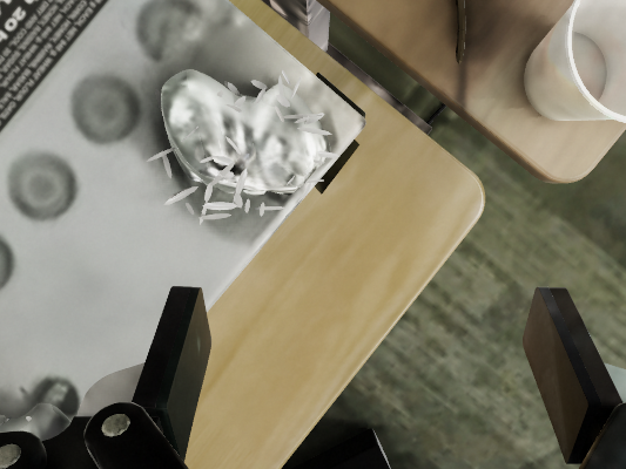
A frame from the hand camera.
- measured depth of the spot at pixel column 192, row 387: 14.1cm
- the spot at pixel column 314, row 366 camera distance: 43.4cm
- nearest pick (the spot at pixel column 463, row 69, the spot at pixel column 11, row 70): The spot at pixel column 11, row 70
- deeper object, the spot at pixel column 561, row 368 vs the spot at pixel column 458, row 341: The spot at pixel column 458, row 341
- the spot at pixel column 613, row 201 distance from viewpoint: 111.3cm
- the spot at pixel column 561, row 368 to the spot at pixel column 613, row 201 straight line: 111.7cm
